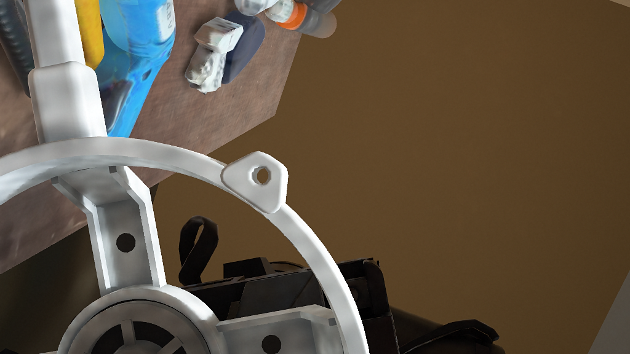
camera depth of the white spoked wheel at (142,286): 5.2 in.
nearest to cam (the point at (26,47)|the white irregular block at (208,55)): The point at (26,47).
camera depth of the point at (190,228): 10.6 in.
